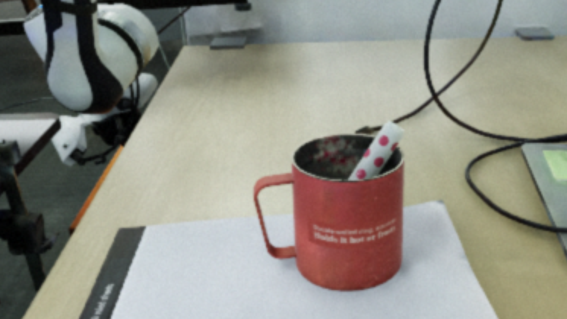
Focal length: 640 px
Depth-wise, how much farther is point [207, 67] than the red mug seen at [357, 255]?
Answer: Roughly 58.2 cm.
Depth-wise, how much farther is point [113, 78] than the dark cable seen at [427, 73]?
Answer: Roughly 18.4 cm.
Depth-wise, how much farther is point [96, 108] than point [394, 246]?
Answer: Roughly 40.3 cm.
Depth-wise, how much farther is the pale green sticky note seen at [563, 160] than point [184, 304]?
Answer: Roughly 17.1 cm.
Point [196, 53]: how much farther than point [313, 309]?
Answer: Roughly 65.8 cm.
